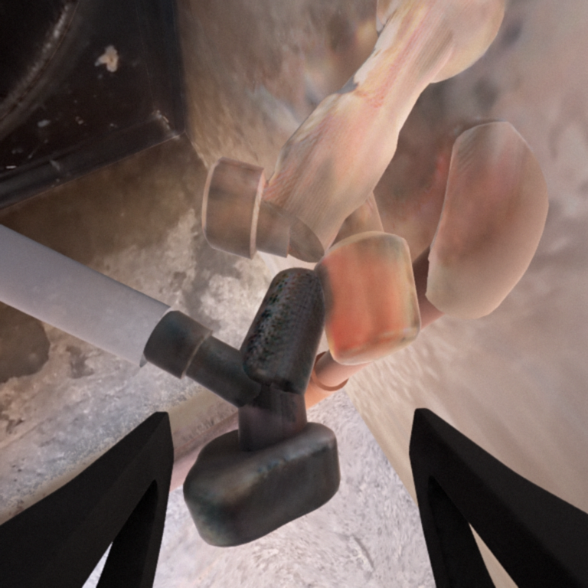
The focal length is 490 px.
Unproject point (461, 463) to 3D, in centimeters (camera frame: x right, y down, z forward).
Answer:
(2.9, 2.9, 8.4)

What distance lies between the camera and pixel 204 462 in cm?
11.8

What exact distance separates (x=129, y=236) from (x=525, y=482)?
422 mm

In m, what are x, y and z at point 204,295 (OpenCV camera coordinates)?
(-0.080, 0.001, 0.438)

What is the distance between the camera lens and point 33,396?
0.395 metres

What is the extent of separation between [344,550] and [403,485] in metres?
0.070

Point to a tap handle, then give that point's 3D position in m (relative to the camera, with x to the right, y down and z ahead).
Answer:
[285,472], at (-0.002, 0.040, 0.109)

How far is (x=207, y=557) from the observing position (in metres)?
0.375

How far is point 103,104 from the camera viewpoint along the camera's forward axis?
41.8 centimetres

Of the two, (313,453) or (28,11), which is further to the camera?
(28,11)

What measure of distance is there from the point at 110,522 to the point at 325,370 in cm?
28.0

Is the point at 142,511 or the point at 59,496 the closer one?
the point at 59,496

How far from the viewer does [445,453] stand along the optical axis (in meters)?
0.091

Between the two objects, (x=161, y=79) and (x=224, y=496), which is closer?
(x=224, y=496)

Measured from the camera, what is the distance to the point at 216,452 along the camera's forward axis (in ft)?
0.397

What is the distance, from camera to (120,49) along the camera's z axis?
1.244 feet

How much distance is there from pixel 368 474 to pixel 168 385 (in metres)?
0.183

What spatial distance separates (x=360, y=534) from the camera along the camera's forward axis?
1.294 ft
